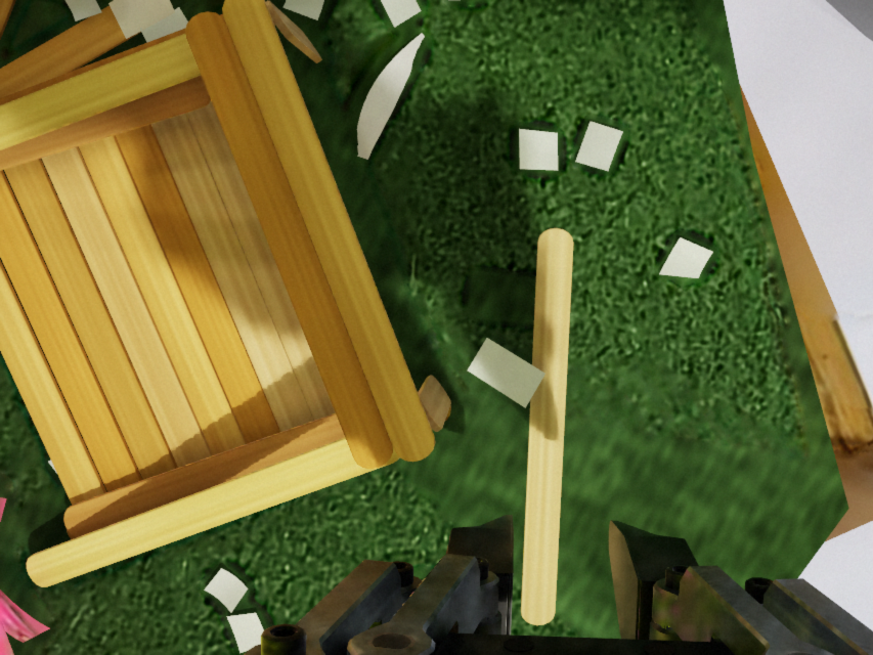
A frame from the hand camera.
* **delta to the white scrap at (533, 156) (gripper frame) (m):** left: 0.01, up: 0.09, forward: 0.03
* **the wooden stick bench at (296, 398) vert. offset from the tool axis, wrist cam (m):** up: 0.03
* **distance from fingertips to the white strip at (369, 119) (m):** 0.12
* **the surface at (651, 352) lateral side vs the fingertips:** right
* **the wooden stick bench at (296, 398) left/right of gripper:** left
* **hand lateral shift for the surface at (94, 261) (m):** left: 0.12
* **gripper tip distance to the wooden stick at (540, 500) (m):** 0.03
* **jaw alignment to the surface at (586, 45) (m):** right: 0.01, up: 0.12
